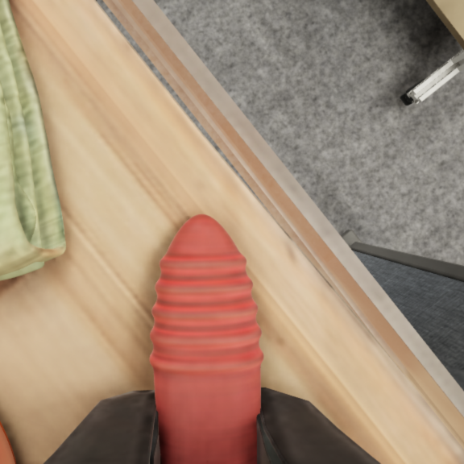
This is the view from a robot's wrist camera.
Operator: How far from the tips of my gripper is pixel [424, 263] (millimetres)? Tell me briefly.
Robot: From the end effector fingertips to pixel [424, 263] it is 434mm.
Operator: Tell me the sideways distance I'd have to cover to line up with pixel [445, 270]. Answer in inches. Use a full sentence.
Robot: The TCP must translate sideways to align with pixel [445, 270], by 9.3in right.
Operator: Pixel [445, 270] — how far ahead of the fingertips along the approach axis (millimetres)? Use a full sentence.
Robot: The forward distance from the fingertips along the gripper's pointing direction to pixel [445, 270] is 321mm.
